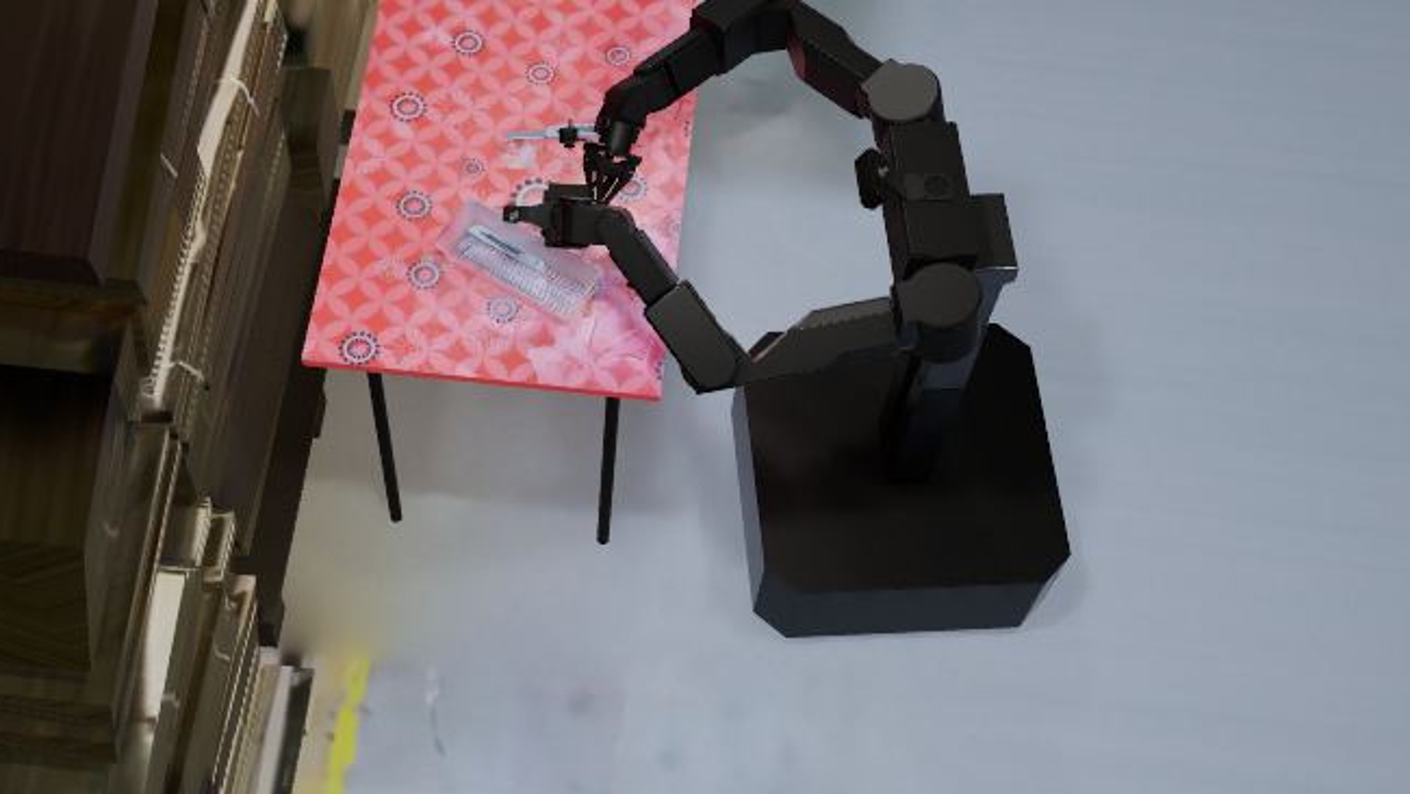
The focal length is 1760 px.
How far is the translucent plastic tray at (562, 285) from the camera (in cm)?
300.9
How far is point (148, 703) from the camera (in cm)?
262.6
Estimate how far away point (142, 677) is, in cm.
264.4
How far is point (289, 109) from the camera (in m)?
3.445
